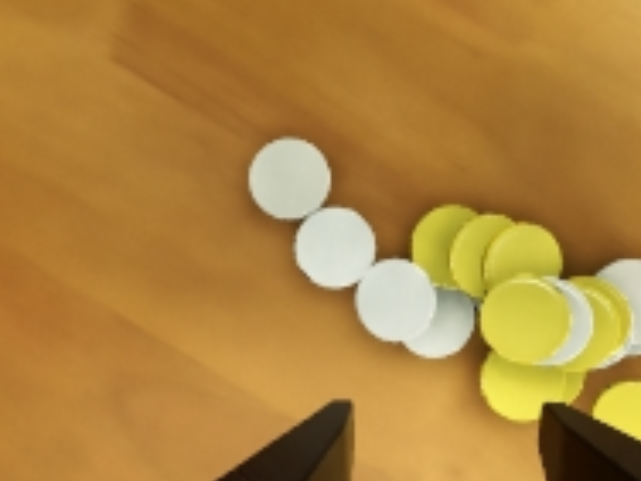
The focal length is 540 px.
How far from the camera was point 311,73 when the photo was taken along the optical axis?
0.203 metres

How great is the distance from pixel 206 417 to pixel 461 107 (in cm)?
14.4

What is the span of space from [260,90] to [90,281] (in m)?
0.092

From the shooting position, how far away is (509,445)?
178mm

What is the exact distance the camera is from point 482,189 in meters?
0.188

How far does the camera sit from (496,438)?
17.9cm

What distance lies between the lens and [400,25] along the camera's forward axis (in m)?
0.199

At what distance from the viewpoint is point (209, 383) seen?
199 mm

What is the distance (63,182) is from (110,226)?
0.024m

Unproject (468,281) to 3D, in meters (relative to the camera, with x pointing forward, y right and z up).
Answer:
(0.174, 0.051, -0.015)

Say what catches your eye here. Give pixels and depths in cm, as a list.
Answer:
- white disc (281, 175): 19.7 cm
- yellow disc (540, 332): 16.0 cm

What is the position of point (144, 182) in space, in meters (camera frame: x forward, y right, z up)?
(0.209, -0.059, 0.018)

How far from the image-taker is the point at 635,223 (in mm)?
178

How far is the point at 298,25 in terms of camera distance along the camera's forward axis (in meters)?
0.205
